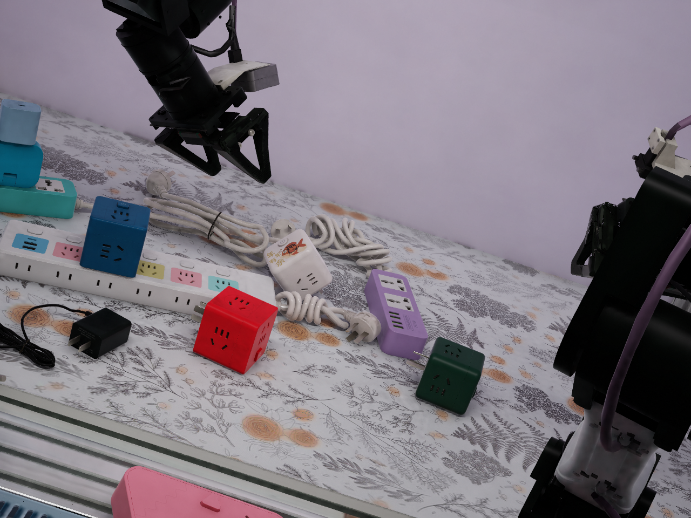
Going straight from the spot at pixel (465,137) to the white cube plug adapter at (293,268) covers 435 millimetres.
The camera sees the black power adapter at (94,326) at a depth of 961 millimetres.
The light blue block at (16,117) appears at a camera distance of 1118 millimetres.
